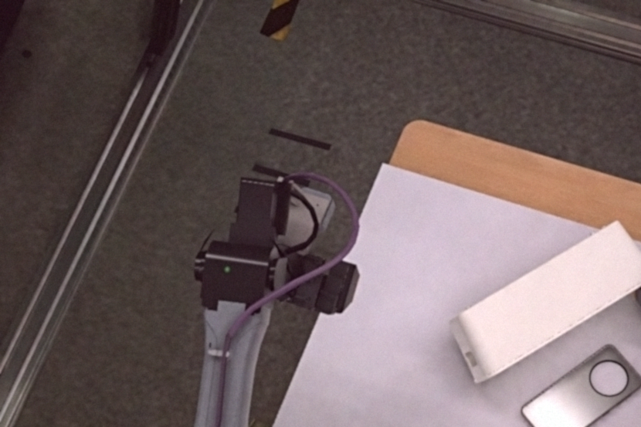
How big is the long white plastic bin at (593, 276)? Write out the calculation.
Real span ≈ 27.2 cm
Edges: (462, 352), (637, 247)
Span in the image = √((637 - 462)² + (352 - 247)²) = 204 px
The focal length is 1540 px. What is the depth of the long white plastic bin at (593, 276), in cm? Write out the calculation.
Depth = focal length × real span / span in the image = 1540 × 27.2 / 204 = 205.3 cm
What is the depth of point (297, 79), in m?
3.029
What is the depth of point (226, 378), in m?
1.569
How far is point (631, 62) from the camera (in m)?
2.987
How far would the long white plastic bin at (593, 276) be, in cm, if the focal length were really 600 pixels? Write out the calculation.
Depth = focal length × real span / span in the image = 600 × 27.2 / 204 = 80.0 cm
